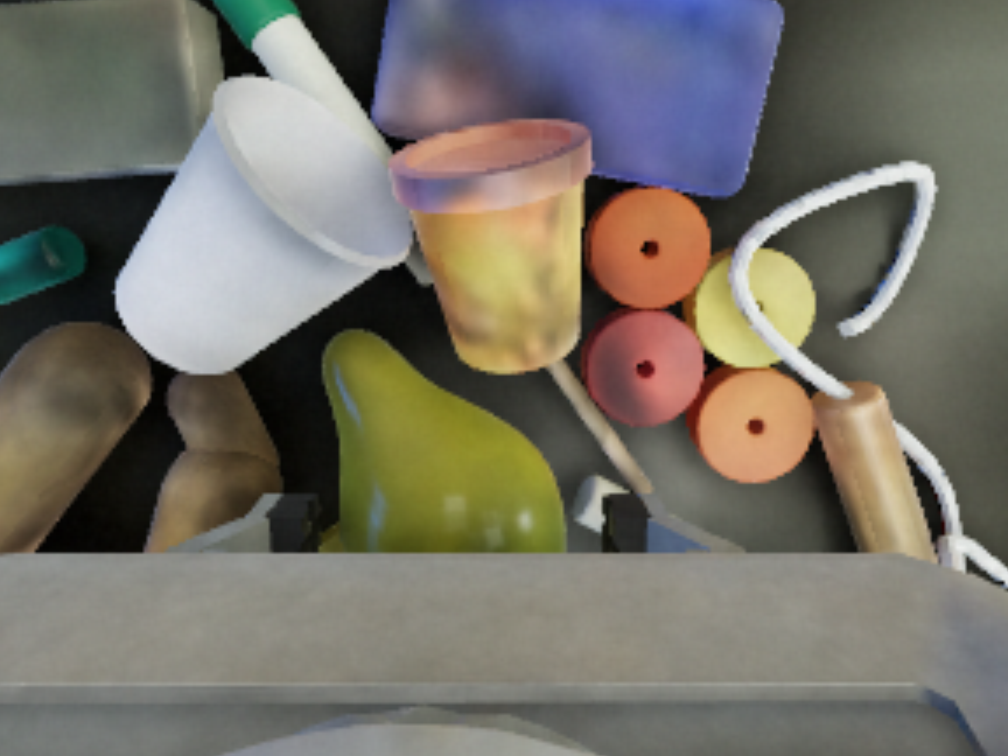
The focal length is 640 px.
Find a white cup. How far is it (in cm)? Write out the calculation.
Pixel: (285, 183)
Edges: (207, 373), (339, 119)
Size in the image = √((339 − 207)² + (373 − 119)²) = 286 px
Actual size ≈ 7.6 cm
Distance from the camera = focal length × actual size ÷ size in the image = 640 × 7.6 ÷ 286 = 17.0 cm
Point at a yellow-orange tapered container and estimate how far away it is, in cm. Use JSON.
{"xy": [526, 236], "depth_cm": 14.5}
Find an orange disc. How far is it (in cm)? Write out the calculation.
Pixel: (614, 225)
Edges: (585, 246), (710, 246)
Size in the image = 710 − 585 = 125 px
Actual size ≈ 3.7 cm
Distance from the camera = focal length × actual size ÷ size in the image = 640 × 3.7 ÷ 125 = 18.9 cm
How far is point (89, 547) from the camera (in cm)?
21.3
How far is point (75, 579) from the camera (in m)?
0.119
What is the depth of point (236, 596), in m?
0.114
